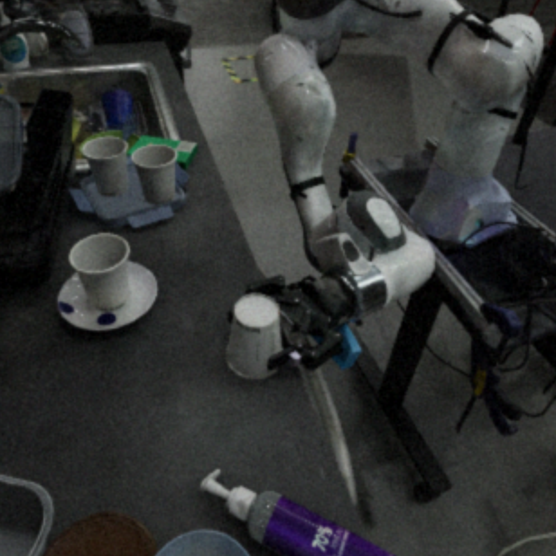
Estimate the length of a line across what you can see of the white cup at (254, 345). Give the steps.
True size ≈ 11.2 cm
Endpoints: (254, 294), (254, 379)
Size in pixels = 379 − 294 = 85 px
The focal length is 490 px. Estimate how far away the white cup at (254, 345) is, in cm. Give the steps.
Depth = focal length × true size ÷ size in pixels = 490 × 11.2 ÷ 85 = 64.6 cm
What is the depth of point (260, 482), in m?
0.538
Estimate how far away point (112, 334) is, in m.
0.682
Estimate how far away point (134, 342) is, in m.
0.674
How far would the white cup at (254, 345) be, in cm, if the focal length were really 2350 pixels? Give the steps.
Depth = focal length × true size ÷ size in pixels = 2350 × 11.2 ÷ 85 = 309.6 cm
